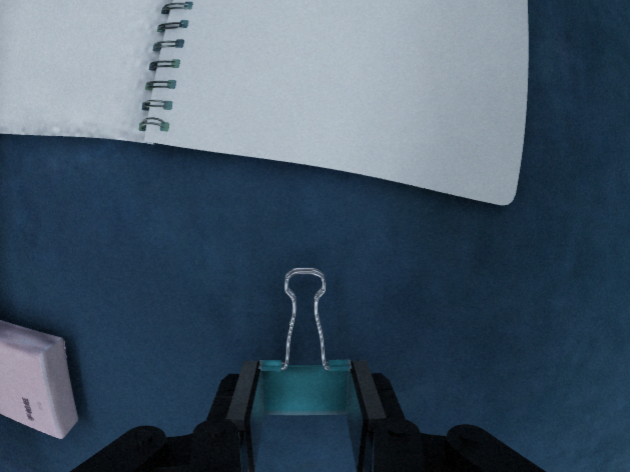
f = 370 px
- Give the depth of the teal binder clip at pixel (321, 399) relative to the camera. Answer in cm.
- 12.2 cm
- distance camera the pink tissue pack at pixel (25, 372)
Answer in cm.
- 12.9 cm
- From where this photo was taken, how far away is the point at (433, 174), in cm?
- 13.8 cm
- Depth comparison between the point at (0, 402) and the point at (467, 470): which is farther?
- The point at (0, 402)
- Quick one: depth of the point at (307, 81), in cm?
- 12.8 cm
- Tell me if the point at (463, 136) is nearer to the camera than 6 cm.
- No
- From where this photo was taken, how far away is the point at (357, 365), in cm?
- 12.2 cm
